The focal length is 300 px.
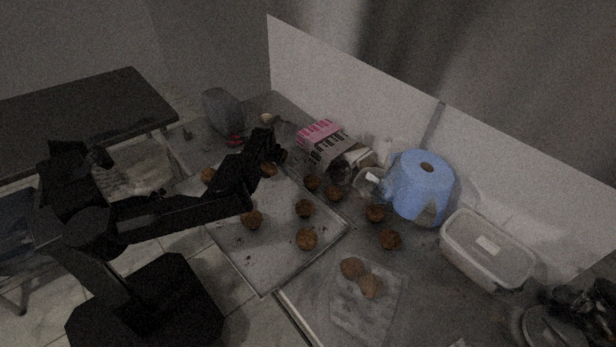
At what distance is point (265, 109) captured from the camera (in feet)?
5.385

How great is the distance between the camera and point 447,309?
922 mm

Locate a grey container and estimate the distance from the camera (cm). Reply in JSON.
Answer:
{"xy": [216, 105], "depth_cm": 136.7}

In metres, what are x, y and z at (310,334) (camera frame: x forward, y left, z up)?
(0.865, -0.008, -0.460)

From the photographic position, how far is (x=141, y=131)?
152.6 centimetres

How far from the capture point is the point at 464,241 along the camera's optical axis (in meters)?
0.964

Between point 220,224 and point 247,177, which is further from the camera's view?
point 220,224

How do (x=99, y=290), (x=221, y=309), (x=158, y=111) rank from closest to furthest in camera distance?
(x=99, y=290), (x=158, y=111), (x=221, y=309)

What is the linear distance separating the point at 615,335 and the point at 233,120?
1467 mm

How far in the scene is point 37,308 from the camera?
1774mm

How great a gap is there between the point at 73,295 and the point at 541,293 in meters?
2.354

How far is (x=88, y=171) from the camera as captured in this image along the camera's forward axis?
877 millimetres

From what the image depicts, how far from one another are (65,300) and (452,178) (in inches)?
87.43

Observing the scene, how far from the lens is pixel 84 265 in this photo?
39.20 inches

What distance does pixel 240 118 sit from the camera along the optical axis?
142.8 centimetres

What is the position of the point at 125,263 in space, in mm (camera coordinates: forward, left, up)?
(1979, 1193, -590)

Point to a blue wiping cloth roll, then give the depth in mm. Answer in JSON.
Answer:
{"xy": [416, 194], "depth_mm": 1055}

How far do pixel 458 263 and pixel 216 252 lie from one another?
155.5 centimetres

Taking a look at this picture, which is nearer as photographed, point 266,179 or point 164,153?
point 266,179
